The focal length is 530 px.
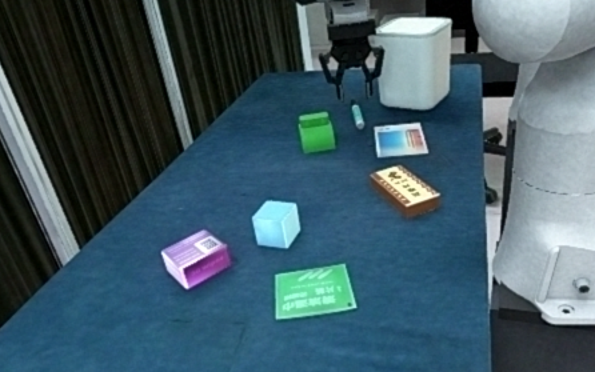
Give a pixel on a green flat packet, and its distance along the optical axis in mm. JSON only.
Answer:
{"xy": [302, 296], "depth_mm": 668}

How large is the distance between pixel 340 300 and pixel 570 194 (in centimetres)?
28.9

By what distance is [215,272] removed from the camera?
0.741 metres

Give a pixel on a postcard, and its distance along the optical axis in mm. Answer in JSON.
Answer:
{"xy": [406, 139], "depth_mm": 1038}

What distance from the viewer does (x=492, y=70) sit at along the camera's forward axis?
6.846 ft

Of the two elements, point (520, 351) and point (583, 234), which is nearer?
point (583, 234)

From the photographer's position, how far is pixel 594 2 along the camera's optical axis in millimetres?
400

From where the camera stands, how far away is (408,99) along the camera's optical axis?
1.158 m

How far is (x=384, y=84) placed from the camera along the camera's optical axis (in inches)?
46.28

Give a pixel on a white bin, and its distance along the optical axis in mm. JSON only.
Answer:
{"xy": [422, 63], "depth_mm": 1101}

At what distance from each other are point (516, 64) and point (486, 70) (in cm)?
13.1

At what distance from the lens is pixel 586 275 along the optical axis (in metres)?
0.551

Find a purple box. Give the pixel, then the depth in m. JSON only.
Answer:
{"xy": [214, 254], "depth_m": 0.730}

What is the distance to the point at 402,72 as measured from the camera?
1136 mm

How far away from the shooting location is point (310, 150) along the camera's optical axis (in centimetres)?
104.6

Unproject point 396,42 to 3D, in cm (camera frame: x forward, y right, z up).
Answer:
(110.9, 20.8, 29.9)

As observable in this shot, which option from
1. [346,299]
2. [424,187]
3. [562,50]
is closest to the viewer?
[562,50]

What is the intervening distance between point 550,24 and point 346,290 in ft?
1.291

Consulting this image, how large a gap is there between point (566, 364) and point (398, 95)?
0.701 meters

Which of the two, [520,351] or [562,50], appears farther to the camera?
[520,351]

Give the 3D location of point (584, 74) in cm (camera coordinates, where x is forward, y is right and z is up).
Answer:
(50.8, 28.1, 10.9)
